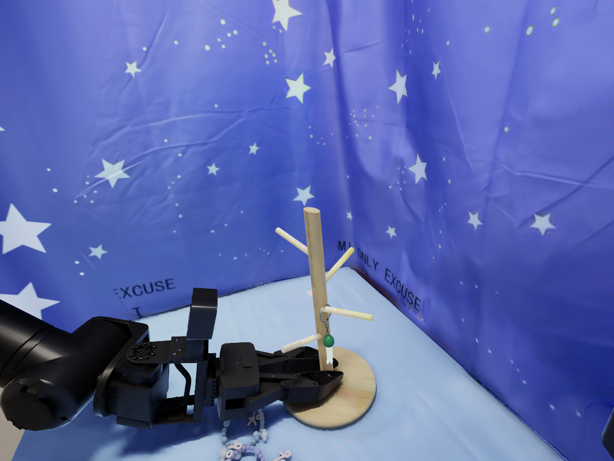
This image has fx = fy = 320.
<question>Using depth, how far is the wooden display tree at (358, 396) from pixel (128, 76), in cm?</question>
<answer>56.2 cm</answer>
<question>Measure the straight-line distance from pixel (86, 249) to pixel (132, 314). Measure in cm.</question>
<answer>17.1 cm</answer>
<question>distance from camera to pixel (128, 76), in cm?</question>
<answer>46.9 cm</answer>
